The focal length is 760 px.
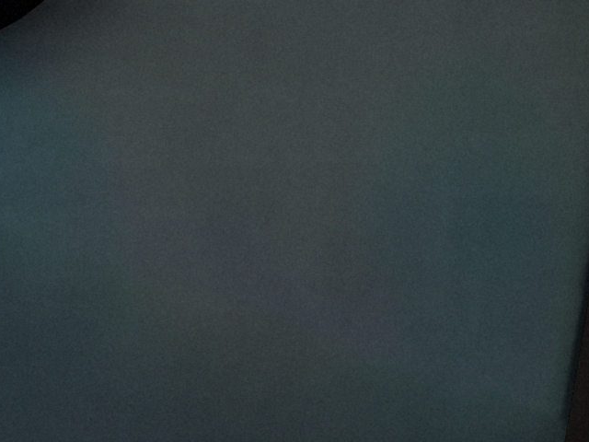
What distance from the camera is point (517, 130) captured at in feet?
0.425

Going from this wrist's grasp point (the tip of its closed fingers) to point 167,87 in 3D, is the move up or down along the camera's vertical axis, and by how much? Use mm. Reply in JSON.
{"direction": "up", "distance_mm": 21}

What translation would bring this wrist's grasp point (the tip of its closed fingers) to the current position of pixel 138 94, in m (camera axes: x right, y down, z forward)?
(-0.026, -0.020, 0.056)

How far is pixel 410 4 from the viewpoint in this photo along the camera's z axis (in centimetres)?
12.0

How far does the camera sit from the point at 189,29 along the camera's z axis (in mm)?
122

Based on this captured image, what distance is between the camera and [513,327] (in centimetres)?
14.8

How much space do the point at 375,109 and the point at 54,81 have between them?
2.10 inches

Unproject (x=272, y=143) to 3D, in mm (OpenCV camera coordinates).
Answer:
(-4, -13, 131)

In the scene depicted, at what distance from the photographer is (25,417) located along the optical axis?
158 mm

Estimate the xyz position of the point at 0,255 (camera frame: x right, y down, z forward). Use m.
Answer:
(-0.054, 0.006, 0.141)

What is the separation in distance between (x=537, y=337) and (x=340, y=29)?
72 mm

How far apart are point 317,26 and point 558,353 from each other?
0.264 feet

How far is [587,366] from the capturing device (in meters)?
0.151

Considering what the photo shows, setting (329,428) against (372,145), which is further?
(329,428)

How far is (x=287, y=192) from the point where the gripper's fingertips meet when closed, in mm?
65

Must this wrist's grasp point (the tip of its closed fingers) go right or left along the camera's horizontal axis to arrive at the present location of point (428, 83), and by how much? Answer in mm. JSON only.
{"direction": "right", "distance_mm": 23}

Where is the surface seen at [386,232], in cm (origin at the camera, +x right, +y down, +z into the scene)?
(1.7, 0.2, 13.8)

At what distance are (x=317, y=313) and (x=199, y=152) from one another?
3.9 centimetres

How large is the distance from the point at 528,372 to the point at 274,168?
0.067 meters

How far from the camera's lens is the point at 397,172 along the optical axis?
13.3 cm

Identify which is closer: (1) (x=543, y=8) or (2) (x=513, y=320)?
(1) (x=543, y=8)

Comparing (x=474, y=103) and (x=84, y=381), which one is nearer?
(x=474, y=103)

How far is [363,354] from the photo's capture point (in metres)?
0.150

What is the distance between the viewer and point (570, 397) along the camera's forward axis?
0.155 m
